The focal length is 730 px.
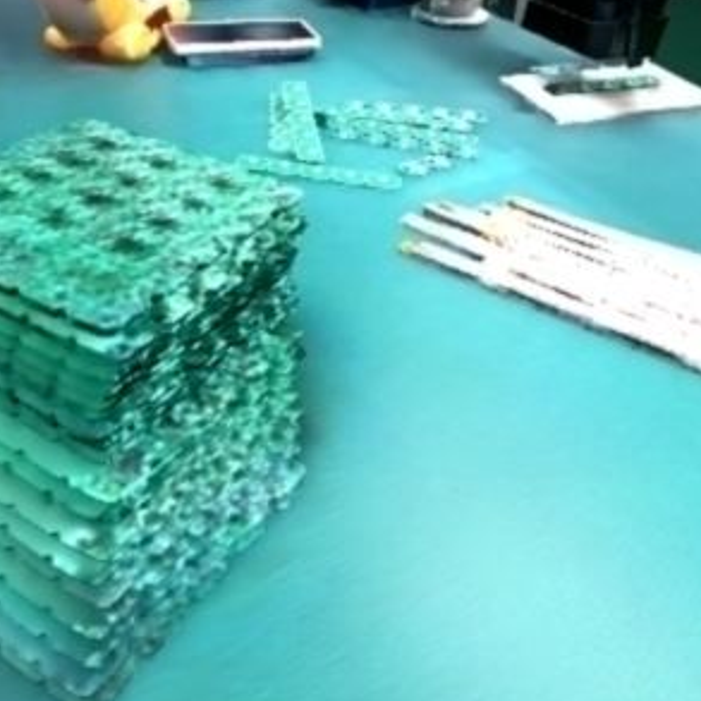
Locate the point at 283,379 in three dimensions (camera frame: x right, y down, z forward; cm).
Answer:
(-3.8, 1.7, 39.2)

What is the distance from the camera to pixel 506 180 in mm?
675

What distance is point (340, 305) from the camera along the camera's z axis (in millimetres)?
499

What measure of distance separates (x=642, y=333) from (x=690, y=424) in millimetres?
75

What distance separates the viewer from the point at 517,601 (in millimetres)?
329

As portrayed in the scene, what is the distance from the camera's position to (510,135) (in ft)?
2.48

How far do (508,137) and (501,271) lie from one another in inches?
10.12

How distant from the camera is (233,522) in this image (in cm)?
33.8

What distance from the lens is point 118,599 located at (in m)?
0.29

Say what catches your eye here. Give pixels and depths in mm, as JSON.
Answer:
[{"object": "stacked board panels", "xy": [99, 240], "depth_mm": 342}]

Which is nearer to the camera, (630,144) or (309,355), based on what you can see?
(309,355)

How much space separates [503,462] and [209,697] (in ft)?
0.65

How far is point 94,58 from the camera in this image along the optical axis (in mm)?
835

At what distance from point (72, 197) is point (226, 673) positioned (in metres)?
0.24

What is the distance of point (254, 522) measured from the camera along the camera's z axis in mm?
339

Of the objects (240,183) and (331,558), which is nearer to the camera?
(331,558)

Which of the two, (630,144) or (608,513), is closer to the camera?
(608,513)

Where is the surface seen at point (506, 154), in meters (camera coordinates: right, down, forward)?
(0.142, -0.180, 0.720)
